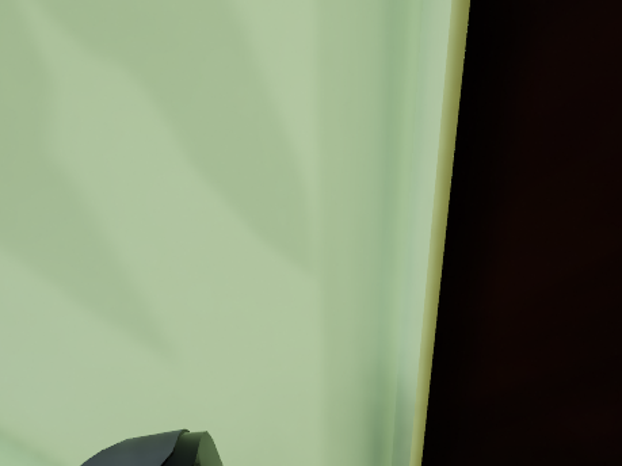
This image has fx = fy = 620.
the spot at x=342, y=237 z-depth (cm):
10.9
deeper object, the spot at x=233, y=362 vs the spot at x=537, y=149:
spot at x=233, y=362
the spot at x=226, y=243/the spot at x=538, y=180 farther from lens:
spot at x=226, y=243
